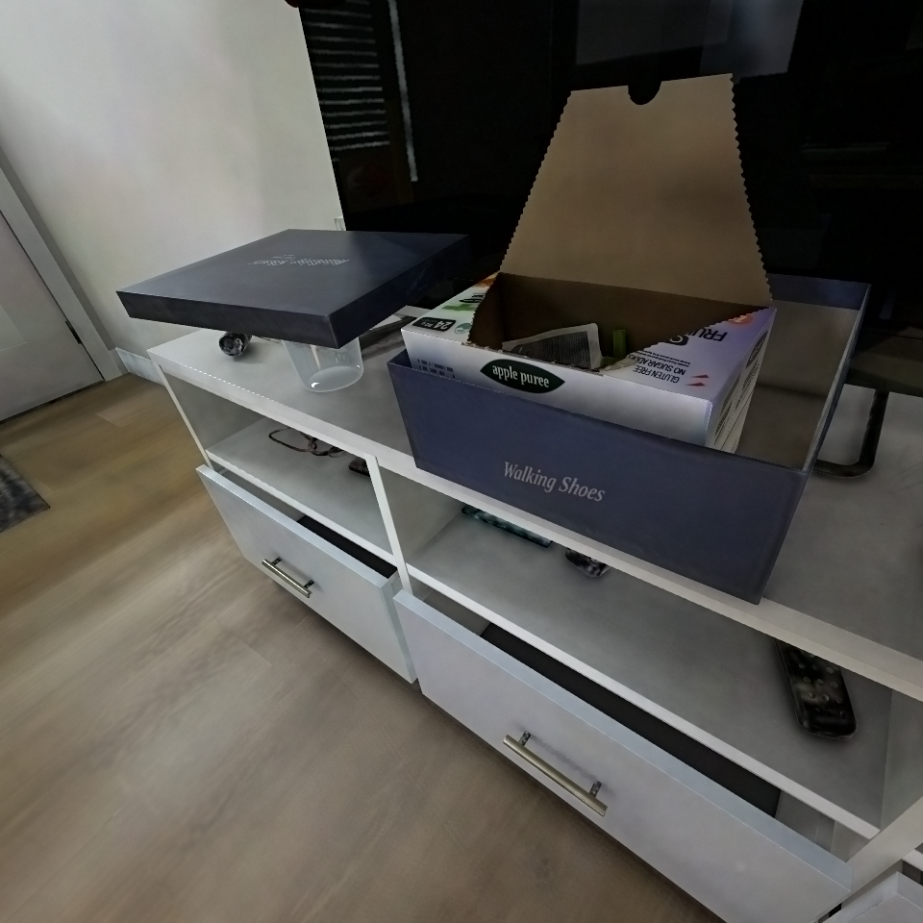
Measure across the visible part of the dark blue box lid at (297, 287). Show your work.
Real size ~ 33.6 cm
Opposite edges: (136, 283), (426, 292)
Size in the image = sqrt((426 - 136)**2 + (292 - 283)**2) = 290 px
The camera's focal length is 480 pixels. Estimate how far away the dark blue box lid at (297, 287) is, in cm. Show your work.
Depth = focal length * real size / size in the image = 480 * 33.6 / 290 = 55.6 cm
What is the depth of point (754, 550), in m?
0.290
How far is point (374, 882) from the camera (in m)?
0.684
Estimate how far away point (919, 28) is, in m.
0.327
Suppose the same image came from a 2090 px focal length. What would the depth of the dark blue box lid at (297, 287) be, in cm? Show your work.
Depth = focal length * real size / size in the image = 2090 * 33.6 / 290 = 242.2 cm
